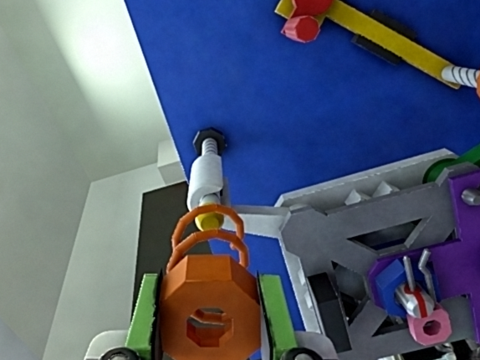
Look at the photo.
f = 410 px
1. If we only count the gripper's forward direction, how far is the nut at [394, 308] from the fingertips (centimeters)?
8.9 centimeters
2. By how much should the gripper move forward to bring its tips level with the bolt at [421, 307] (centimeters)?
7.6 centimeters
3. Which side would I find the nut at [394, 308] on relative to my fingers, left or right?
right
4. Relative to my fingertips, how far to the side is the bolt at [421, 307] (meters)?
0.126 meters to the right
